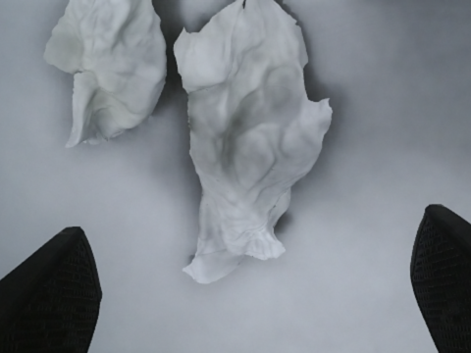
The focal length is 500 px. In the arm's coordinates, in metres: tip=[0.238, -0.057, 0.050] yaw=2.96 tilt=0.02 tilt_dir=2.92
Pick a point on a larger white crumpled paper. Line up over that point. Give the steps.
Larger white crumpled paper: at (242, 128)
Where the gripper would land: (255, 183)
Error right in the image ~ -0.003 m
Error up in the image ~ 0.015 m
Image right, in the arm's axes = (cos(yaw), sin(yaw)) = (cos(2.96), sin(2.96)) = (-0.984, 0.181)
Image up, in the arm's axes = (-sin(yaw), cos(yaw)) = (-0.181, -0.984)
Move = error right * image right + error up * image up = -0.003 * (-0.984, 0.181) + 0.015 * (-0.181, -0.984) = (0.000, -0.015) m
Target = tip + move = (0.238, -0.057) + (0.000, -0.015) = (0.238, -0.072) m
Length of the move = sqrt(0.000**2 + (-0.015)**2) = 0.015 m
Lined up already (within 0.02 m)? 0.015 < 0.02, so yes
